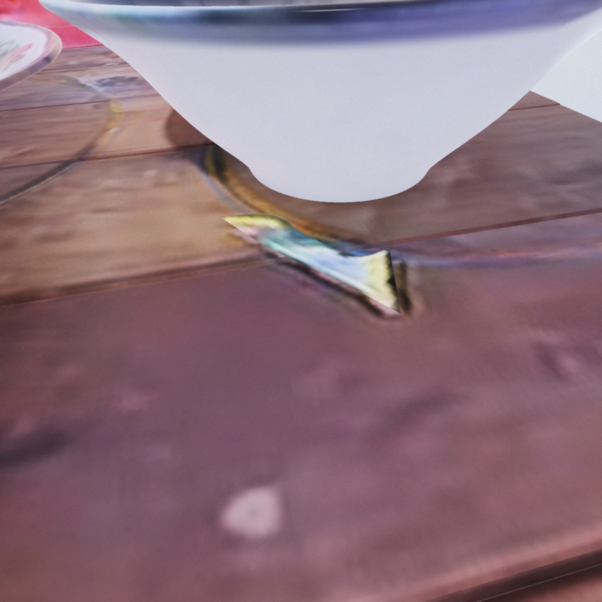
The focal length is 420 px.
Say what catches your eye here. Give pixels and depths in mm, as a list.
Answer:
- white bowl (340, 80): 79 mm

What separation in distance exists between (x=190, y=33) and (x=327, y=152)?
0.140 feet

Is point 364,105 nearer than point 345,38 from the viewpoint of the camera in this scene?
No

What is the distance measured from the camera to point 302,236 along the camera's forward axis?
0.390ft

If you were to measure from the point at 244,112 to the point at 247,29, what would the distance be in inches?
1.17

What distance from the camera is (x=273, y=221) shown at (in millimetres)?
122

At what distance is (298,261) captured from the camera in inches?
4.34

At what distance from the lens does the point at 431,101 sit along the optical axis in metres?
0.09

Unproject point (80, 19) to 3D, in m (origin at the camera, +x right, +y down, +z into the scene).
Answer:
(-0.042, -0.054, 0.081)

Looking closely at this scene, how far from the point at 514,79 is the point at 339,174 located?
0.150 feet

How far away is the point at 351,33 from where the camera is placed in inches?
2.57

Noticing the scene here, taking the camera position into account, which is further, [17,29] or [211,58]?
[17,29]

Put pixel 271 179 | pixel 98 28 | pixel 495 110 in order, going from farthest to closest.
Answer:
pixel 271 179 → pixel 495 110 → pixel 98 28

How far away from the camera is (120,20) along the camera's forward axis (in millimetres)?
73

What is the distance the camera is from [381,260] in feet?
0.34

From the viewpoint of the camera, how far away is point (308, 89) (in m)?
0.08

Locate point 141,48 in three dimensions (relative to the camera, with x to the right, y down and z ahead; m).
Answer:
(-0.032, -0.050, 0.084)

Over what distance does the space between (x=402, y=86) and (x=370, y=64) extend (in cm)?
1.1
